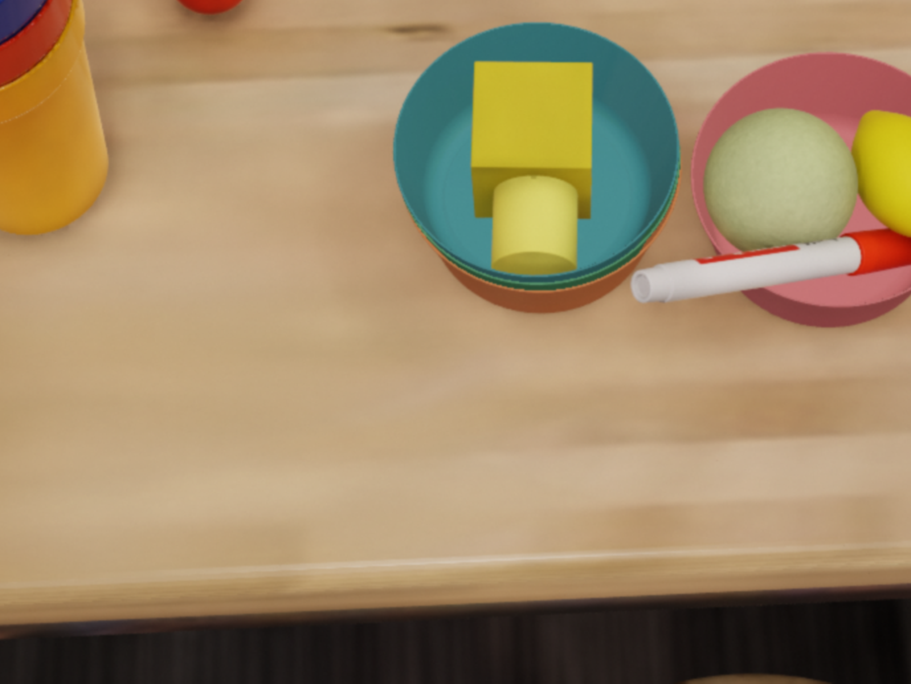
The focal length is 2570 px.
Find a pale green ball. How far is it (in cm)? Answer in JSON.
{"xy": [783, 175], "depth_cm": 105.9}
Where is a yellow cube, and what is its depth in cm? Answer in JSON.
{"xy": [523, 137], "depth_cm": 106.9}
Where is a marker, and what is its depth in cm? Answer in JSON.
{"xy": [869, 259], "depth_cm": 107.6}
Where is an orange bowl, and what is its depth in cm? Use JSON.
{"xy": [583, 294], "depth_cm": 108.2}
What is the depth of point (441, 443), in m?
1.085
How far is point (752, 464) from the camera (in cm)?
107.7
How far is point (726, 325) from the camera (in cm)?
110.5
